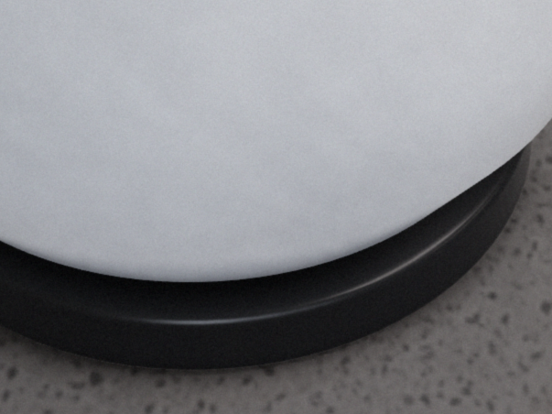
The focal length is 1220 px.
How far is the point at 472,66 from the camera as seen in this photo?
0.174 meters

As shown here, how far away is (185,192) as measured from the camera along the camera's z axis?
17.9 cm

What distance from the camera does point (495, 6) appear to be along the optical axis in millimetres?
169

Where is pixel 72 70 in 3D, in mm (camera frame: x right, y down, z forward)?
(-27, -18, 161)

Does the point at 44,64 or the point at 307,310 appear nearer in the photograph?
the point at 44,64

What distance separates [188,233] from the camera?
0.619 feet

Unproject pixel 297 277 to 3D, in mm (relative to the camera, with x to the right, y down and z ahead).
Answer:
(4, 13, 225)

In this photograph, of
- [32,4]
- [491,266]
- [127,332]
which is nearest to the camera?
[32,4]

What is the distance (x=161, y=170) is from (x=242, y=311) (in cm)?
5.4

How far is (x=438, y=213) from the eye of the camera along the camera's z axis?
23.7 centimetres

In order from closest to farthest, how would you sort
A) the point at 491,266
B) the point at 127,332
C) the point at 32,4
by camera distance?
the point at 32,4
the point at 127,332
the point at 491,266

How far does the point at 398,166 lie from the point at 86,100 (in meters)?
0.050

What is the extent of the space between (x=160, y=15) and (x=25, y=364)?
0.099m

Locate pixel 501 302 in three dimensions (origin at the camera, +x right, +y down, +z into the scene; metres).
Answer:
(0.045, 0.019, 0.242)

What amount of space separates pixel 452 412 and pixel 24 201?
8.9 cm

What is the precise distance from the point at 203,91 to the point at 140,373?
0.083 m

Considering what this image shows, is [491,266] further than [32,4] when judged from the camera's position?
Yes

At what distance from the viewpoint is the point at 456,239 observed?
0.235 m

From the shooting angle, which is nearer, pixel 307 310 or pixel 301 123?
pixel 301 123

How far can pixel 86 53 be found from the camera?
0.521 feet

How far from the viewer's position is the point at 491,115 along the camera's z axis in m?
0.188

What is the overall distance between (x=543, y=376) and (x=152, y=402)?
0.073 metres

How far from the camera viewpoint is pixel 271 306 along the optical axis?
0.728ft
